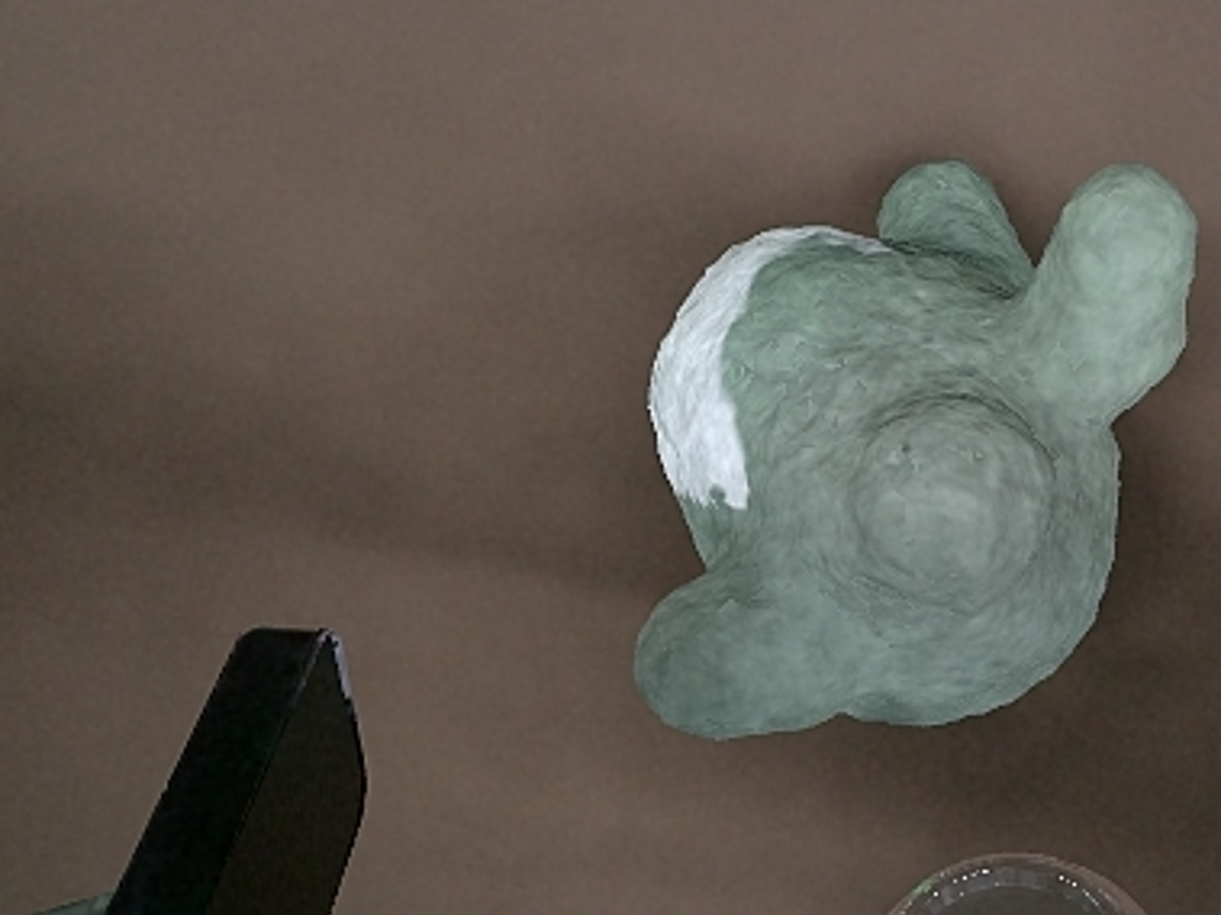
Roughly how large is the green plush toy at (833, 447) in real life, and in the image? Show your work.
True size ≈ 7.0 cm
Endpoints: (657, 438), (1117, 462)
Size in pixels = √((1117 - 657)² + (462 - 438)²) = 461 px
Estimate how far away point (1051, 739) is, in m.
0.281
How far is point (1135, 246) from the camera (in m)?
0.170
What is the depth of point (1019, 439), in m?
0.169
